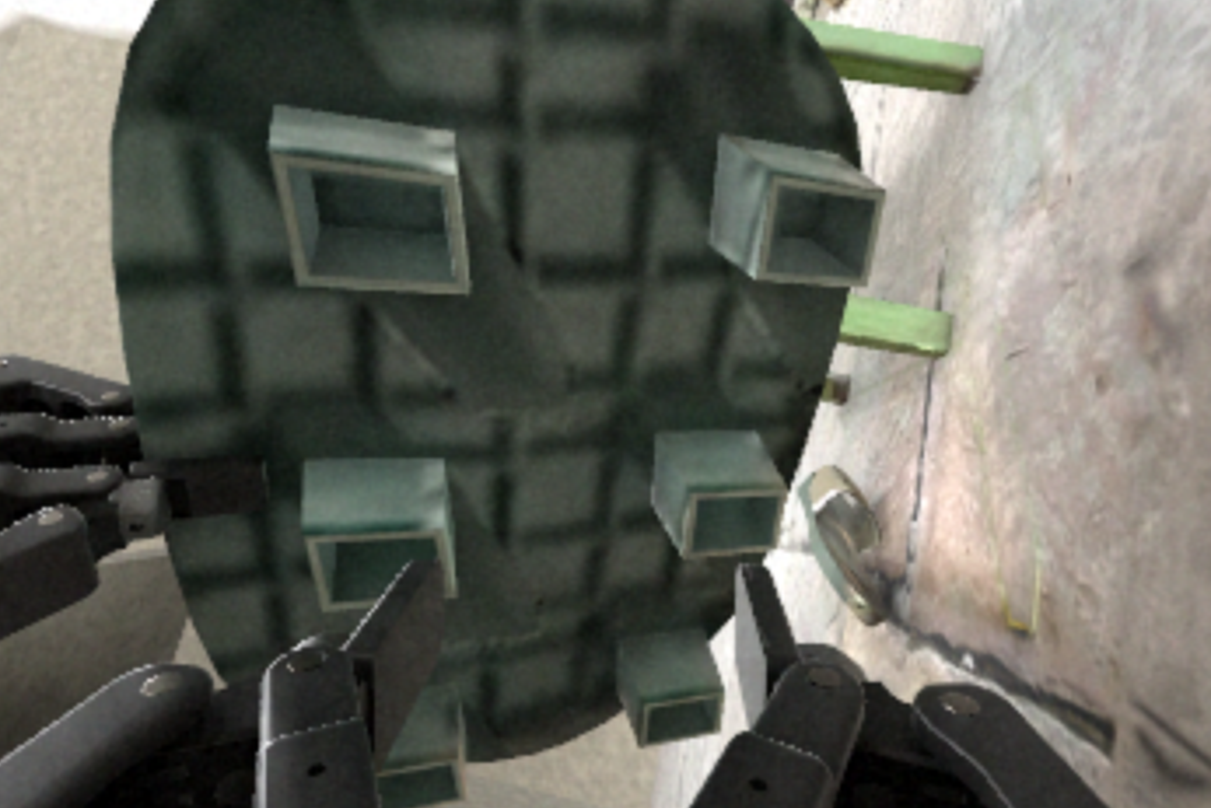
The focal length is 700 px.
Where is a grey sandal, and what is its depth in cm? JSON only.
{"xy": [831, 515], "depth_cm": 77.6}
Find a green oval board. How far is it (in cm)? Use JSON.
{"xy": [435, 159], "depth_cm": 18.5}
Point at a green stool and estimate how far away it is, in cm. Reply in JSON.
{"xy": [922, 54], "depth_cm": 71.7}
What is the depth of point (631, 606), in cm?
33.8
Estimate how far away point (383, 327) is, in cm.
23.0
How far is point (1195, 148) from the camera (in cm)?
36.1
